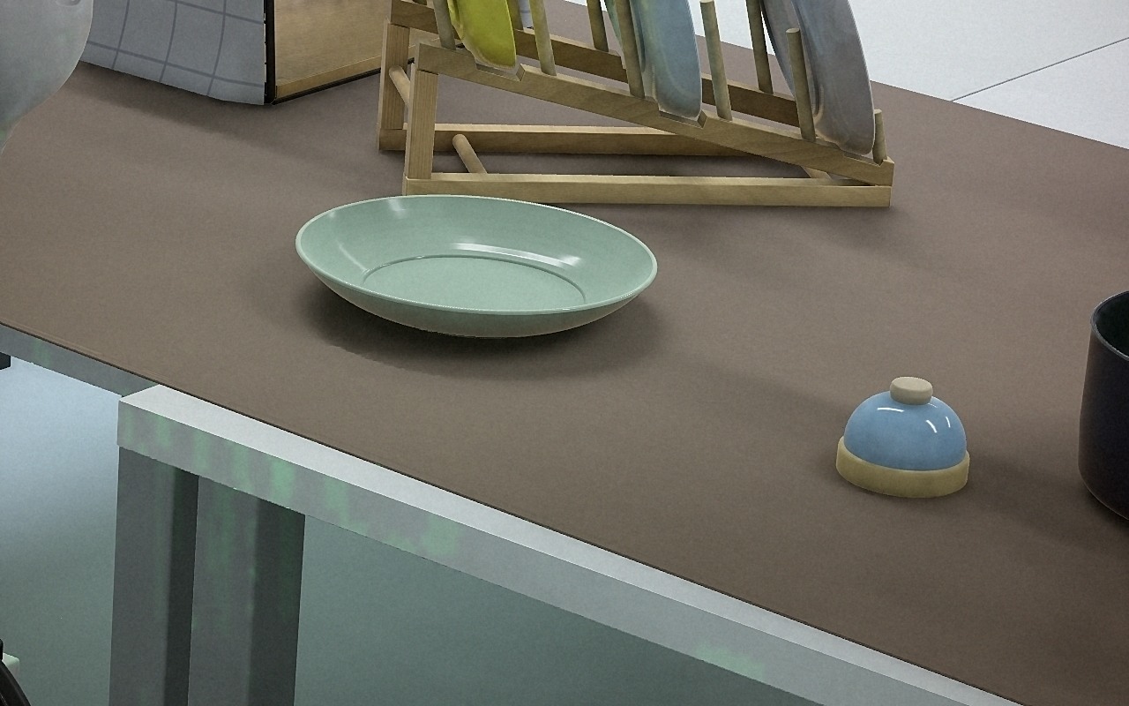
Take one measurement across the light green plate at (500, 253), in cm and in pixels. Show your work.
Actual size ≈ 19.2 cm
Opposite edges: (299, 256), (654, 278)
Apparent size = sqrt((654 - 299)^2 + (278 - 256)^2) = 356 px
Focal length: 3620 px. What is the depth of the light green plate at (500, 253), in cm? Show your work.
Distance from the camera = focal length * actual size / apparent size = 3620 * 19.2 / 356 = 195.2 cm
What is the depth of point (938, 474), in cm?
176.0
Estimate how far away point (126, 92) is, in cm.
230.9
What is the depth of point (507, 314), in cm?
187.7
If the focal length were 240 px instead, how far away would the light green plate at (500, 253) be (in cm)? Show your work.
Distance from the camera = focal length * actual size / apparent size = 240 * 19.2 / 356 = 12.9 cm
